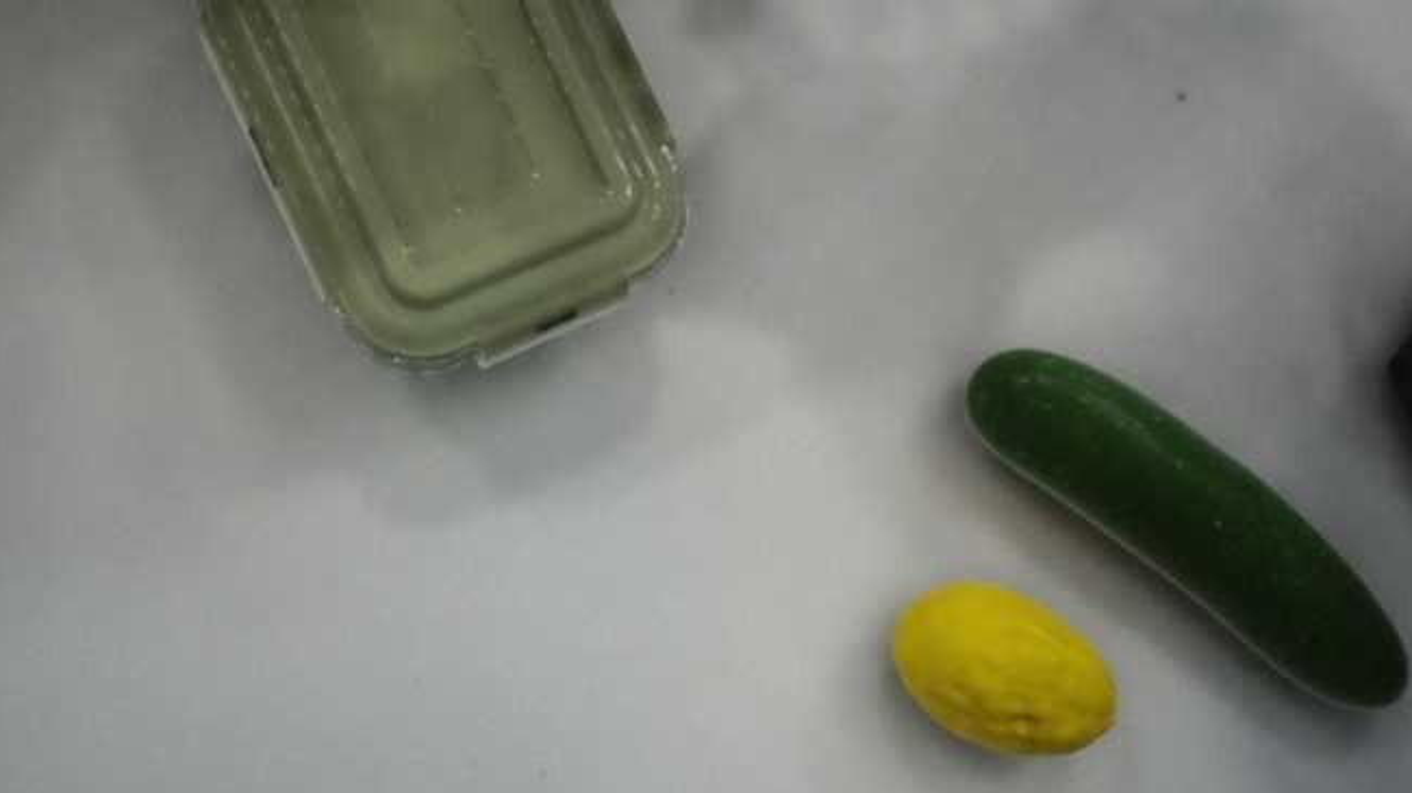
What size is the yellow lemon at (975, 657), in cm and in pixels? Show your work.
Actual span ~ 6.7 cm
Opposite edges: (899, 619), (1111, 725)
Apparent span = sqrt((1111 - 899)**2 + (725 - 619)**2) = 237 px
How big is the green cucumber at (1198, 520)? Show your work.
Actual span ~ 16.5 cm
Opposite edges: (987, 358), (1409, 681)
Apparent span = sqrt((1409 - 987)**2 + (681 - 358)**2) = 531 px
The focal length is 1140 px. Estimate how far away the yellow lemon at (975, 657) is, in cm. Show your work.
Distance = focal length * actual span / apparent span = 1140 * 6.7 / 237 = 32.2 cm
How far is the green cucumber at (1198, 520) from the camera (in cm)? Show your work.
Distance = focal length * actual span / apparent span = 1140 * 16.5 / 531 = 35.4 cm
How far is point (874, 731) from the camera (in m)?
0.365
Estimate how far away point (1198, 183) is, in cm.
39.4
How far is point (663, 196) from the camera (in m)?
0.314
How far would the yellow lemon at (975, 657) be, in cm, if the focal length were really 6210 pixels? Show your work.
Distance = focal length * actual span / apparent span = 6210 * 6.7 / 237 = 175.6 cm
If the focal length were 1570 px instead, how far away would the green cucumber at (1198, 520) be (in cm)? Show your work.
Distance = focal length * actual span / apparent span = 1570 * 16.5 / 531 = 48.8 cm
